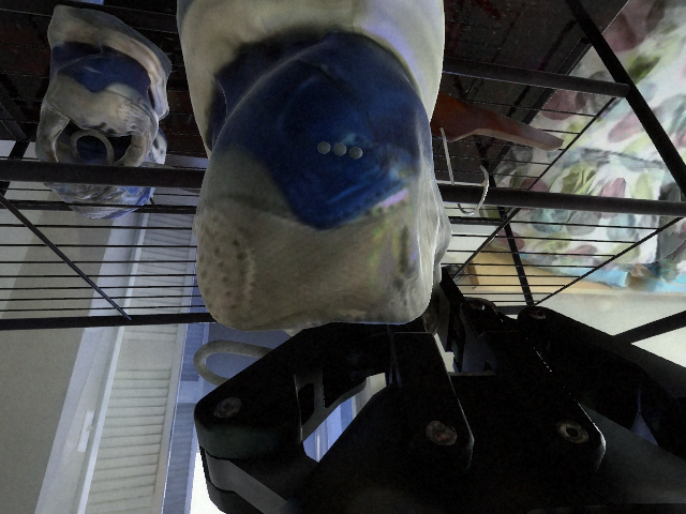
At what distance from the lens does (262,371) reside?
93mm

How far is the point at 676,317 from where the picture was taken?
1.154ft

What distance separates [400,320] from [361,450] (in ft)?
0.097

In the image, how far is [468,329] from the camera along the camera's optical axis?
0.112m

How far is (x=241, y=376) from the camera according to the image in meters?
0.092

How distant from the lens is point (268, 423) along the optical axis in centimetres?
7.7

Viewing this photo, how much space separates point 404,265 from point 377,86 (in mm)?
43

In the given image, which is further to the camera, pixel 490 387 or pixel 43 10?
pixel 43 10

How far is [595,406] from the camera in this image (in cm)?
10.2

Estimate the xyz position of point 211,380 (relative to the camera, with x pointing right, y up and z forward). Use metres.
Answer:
(-0.060, -0.057, 0.172)

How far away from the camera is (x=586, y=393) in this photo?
0.103 meters

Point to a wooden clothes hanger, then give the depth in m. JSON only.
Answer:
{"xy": [456, 117], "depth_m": 0.347}

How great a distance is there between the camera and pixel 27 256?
1228mm

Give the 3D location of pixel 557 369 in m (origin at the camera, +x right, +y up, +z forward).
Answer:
(0.072, -0.038, 0.116)

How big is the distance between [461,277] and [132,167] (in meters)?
1.320

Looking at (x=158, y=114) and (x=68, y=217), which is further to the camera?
(x=68, y=217)

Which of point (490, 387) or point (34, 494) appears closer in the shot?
point (490, 387)
